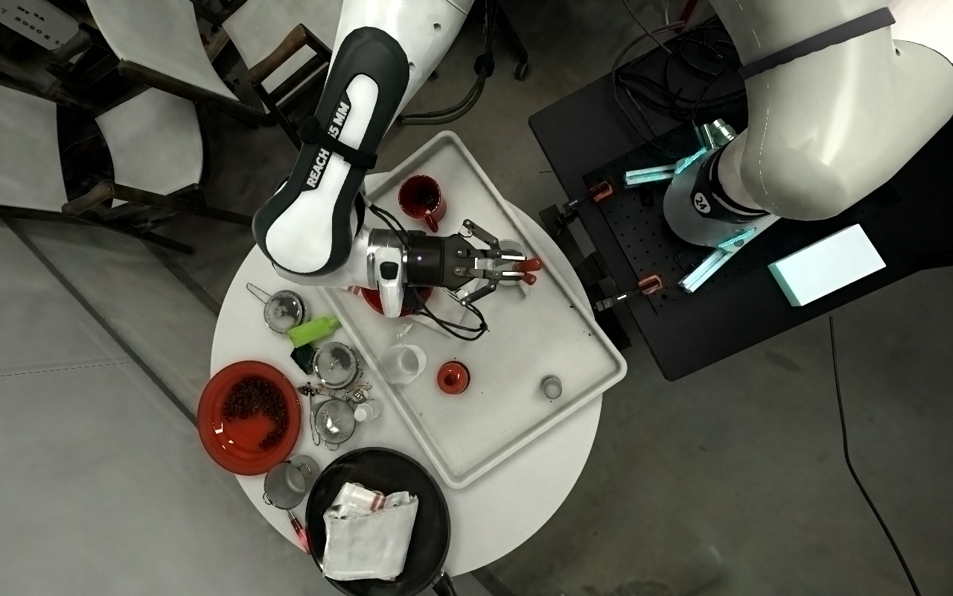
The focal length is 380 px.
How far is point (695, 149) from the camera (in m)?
0.716
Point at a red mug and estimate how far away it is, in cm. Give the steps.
Position in the image: (431, 220)
Edges: (402, 184), (445, 213)
Apparent span = sqrt((445 - 402)**2 + (213 - 184)**2) = 52 px
Real span ~ 11.0 cm
Depth = focal length * real span / apparent span = 380 * 11.0 / 52 = 80.4 cm
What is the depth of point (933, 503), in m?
1.306
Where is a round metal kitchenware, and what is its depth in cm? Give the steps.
Position in the image: (277, 314)
Edges: (282, 292), (282, 333)
Apparent span = 333 - 292 = 41 px
Real span ~ 9.4 cm
Depth = focal length * real span / apparent span = 380 * 9.4 / 41 = 87.1 cm
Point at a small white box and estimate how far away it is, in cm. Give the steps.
Position in the image: (834, 263)
Edges: (815, 242), (837, 289)
Apparent span = sqrt((837 - 815)**2 + (289 - 242)**2) = 52 px
Real span ~ 8.8 cm
Depth = focal length * real span / apparent span = 380 * 8.8 / 52 = 64.3 cm
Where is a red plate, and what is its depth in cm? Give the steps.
Position in the image: (233, 440)
Edges: (249, 360), (249, 476)
Apparent span = 476 - 360 = 116 px
Real span ~ 25.8 cm
Depth = focal length * real span / apparent span = 380 * 25.8 / 116 = 84.5 cm
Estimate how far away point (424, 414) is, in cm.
82.5
